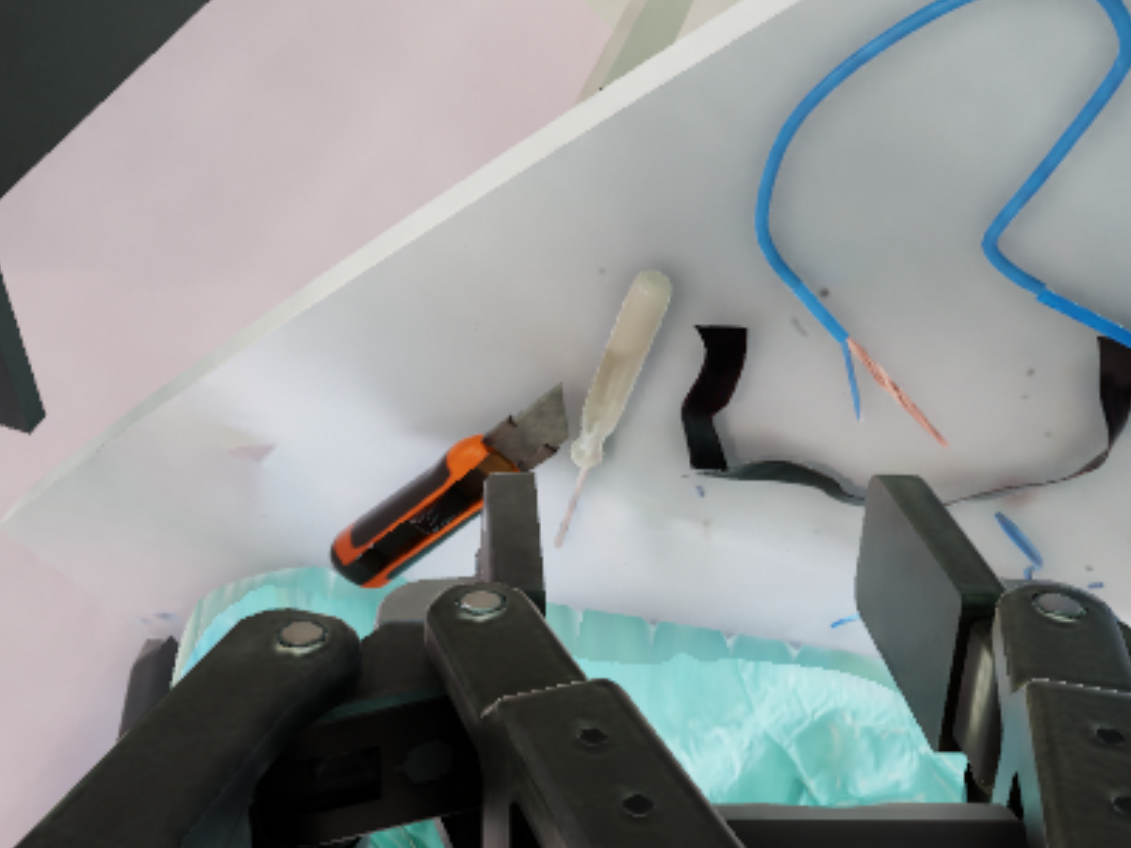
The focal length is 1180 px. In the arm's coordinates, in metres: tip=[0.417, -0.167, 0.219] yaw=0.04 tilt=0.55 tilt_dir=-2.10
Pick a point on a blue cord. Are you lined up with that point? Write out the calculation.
Blue cord: at (1022, 199)
Going straight down, the gripper lands at: (841, 10)
Offset right in the image ≈ 0.054 m
Offset up in the image ≈ -0.038 m
Image right, in the arm's axes = (cos(yaw), sin(yaw)) = (cos(0.04), sin(0.04)) = (0.999, 0.040)
Image up, in the arm's axes = (-sin(yaw), cos(yaw)) = (-0.040, 0.999)
Move = offset right · image right + offset up · image up = 0.054 · (0.999, 0.040) + (-0.038) · (-0.040, 0.999) = (0.055, -0.036) m
Goal = tip + move = (0.417, -0.167) + (0.055, -0.036) = (0.472, -0.203) m
Length of the move = √(0.055² + (-0.036)²) = 0.066 m
Lined up (within 0.02 m)? 0.066 ≥ 0.02, so no
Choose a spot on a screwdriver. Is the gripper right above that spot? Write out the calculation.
Screwdriver: at (617, 377)
Going straight down, the gripper lands at: (841, 10)
Offset right in the image ≈ -0.041 m
Offset up in the image ≈ -0.122 m
Image right, in the arm's axes = (cos(yaw), sin(yaw)) = (cos(0.04), sin(0.04)) = (0.999, 0.040)
Image up, in the arm's axes = (-sin(yaw), cos(yaw)) = (-0.040, 0.999)
Move = offset right · image right + offset up · image up = -0.041 · (0.999, 0.040) + (-0.122) · (-0.040, 0.999) = (-0.036, -0.124) m
Goal = tip + move = (0.417, -0.167) + (-0.036, -0.124) = (0.381, -0.291) m
Length of the move = √((-0.036)² + (-0.124)²) = 0.129 m
Lined up (within 0.02 m)? 0.129 ≥ 0.02, so no
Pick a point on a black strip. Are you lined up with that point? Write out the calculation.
Black strip: at (713, 368)
Going straight down, the gripper lands at: (841, 10)
Offset right in the image ≈ -0.013 m
Offset up in the image ≈ -0.119 m
Image right, in the arm's axes = (cos(yaw), sin(yaw)) = (cos(0.04), sin(0.04)) = (0.999, 0.040)
Image up, in the arm's axes = (-sin(yaw), cos(yaw)) = (-0.040, 0.999)
Move = offset right · image right + offset up · image up = -0.013 · (0.999, 0.040) + (-0.119) · (-0.040, 0.999) = (-0.008, -0.119) m
Goal = tip + move = (0.417, -0.167) + (-0.008, -0.119) = (0.409, -0.286) m
Length of the move = √((-0.008)² + (-0.119)²) = 0.119 m
Lined up (within 0.02 m)? 0.119 ≥ 0.02, so no
